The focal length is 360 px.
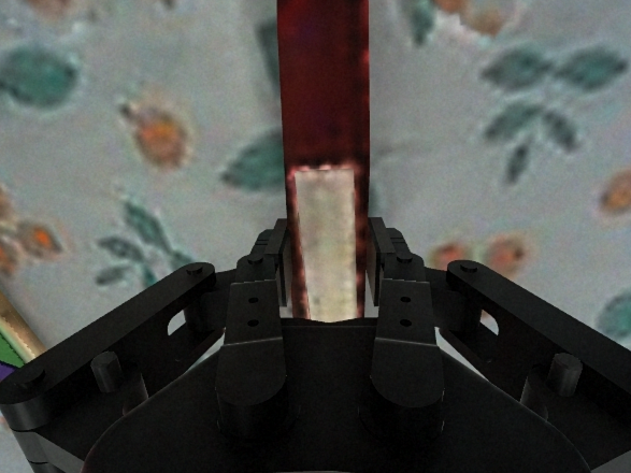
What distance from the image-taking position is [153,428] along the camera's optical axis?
6.2 cm

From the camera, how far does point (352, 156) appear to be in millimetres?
129

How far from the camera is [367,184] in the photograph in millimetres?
134

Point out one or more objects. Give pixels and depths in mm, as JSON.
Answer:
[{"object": "dark red long bar", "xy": [319, 96], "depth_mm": 121}]

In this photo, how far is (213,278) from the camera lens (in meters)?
0.111

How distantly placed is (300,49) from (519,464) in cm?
11.8

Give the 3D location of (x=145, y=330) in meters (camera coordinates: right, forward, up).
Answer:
(-0.042, 0.089, -0.024)

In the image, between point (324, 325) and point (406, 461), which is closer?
point (406, 461)

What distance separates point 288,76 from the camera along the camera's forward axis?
119 mm

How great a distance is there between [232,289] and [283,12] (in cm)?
8.6

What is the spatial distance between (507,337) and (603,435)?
2.7 centimetres

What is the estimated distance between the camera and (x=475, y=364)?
0.103 meters

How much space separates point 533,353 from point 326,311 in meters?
0.087

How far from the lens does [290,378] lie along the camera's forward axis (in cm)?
7.2

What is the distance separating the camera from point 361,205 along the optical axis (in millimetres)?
137

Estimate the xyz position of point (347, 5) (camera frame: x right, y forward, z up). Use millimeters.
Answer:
(10, 110, 71)

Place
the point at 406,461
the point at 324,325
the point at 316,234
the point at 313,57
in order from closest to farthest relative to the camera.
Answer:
the point at 406,461 < the point at 324,325 < the point at 313,57 < the point at 316,234

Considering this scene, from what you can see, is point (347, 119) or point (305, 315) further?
point (305, 315)
